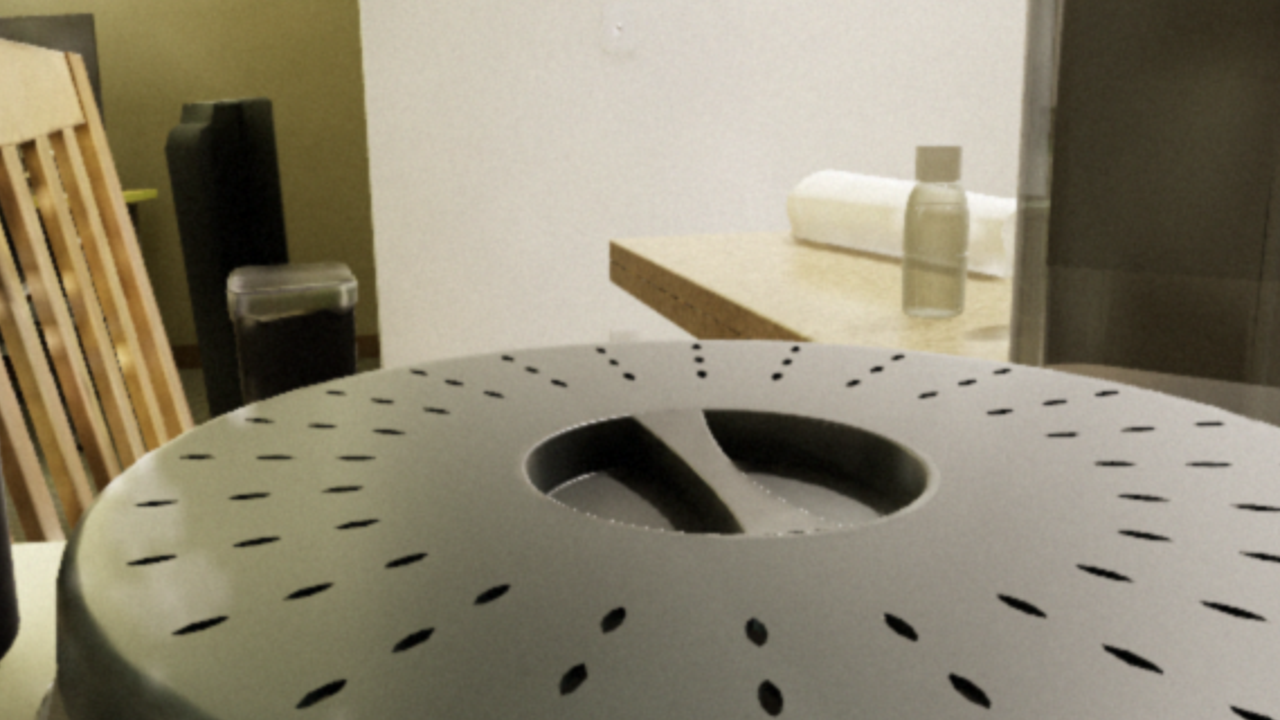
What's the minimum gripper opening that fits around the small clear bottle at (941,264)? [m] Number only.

0.034

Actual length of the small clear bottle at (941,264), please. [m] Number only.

0.075

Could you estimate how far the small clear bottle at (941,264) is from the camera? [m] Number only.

0.615

